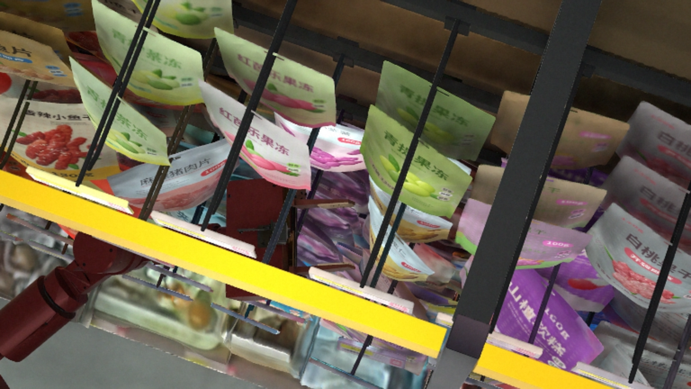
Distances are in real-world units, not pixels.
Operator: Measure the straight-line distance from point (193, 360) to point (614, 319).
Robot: 1.02 metres
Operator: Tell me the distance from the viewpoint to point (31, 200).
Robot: 1.51 metres
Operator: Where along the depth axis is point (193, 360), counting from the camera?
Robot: 3.13 metres
